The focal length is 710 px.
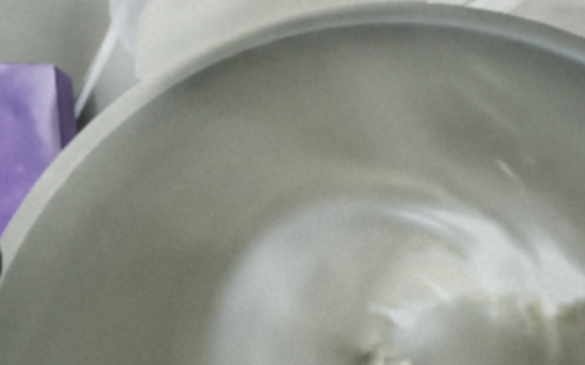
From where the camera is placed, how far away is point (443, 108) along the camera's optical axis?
0.188 m

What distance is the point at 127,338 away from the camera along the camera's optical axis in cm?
21.4

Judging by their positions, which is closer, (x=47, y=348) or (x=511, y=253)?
(x=47, y=348)

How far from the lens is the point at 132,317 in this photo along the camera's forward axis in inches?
8.42

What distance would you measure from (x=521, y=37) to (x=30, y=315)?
0.400 ft

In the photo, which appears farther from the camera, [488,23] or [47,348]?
[47,348]

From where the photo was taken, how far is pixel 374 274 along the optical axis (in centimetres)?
26.8

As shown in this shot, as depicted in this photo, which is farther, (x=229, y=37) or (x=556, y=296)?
(x=556, y=296)

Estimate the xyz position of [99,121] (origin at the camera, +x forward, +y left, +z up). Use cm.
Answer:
(14.9, 4.1, 1.3)

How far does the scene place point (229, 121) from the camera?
0.176m

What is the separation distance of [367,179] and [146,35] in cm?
12.7

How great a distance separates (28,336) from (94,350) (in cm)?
3.7

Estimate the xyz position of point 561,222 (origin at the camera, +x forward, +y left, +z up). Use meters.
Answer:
(0.220, -0.083, -0.012)

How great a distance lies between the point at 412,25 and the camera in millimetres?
148

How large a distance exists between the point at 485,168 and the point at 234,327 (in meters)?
0.112

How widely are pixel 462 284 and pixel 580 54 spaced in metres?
0.137

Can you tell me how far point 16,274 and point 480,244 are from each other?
0.172m

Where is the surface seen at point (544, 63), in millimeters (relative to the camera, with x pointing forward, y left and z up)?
(149, -53, 25)

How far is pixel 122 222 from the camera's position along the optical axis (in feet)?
0.588

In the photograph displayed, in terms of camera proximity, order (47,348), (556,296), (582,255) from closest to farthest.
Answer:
(47,348) → (582,255) → (556,296)

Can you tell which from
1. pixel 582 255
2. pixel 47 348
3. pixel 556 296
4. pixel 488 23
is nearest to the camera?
pixel 488 23

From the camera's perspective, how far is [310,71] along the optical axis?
0.536 ft

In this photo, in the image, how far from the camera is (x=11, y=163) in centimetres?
26.3
